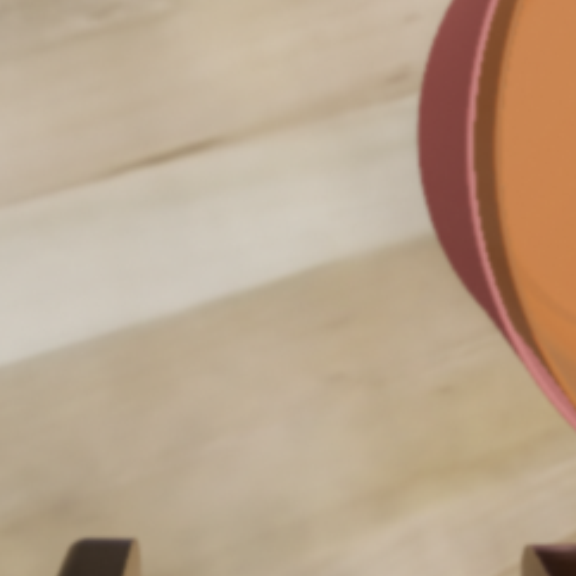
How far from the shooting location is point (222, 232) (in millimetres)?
184

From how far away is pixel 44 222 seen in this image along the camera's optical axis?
0.175m

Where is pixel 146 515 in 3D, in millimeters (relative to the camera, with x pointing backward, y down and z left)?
(-190, 41, 26)

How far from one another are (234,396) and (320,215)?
0.037 m

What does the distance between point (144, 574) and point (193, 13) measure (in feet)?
0.334

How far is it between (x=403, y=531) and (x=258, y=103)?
88 mm

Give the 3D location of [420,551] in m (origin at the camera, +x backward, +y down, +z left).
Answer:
(-0.206, 0.051, -0.026)

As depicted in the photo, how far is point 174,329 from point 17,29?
6.0cm

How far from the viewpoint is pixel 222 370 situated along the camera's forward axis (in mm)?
189

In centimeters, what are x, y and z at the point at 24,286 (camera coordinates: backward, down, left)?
(-17.7, 0.0, 4.6)

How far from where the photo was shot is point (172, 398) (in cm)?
18.7

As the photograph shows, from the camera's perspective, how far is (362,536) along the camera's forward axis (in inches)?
7.95

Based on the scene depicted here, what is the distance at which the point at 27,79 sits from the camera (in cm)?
17.0

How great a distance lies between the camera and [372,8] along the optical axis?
0.184 m

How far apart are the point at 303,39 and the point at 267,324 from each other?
53mm

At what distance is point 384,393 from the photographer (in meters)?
0.198

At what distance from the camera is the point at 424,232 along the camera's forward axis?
0.195 metres

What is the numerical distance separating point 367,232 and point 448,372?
3.3cm
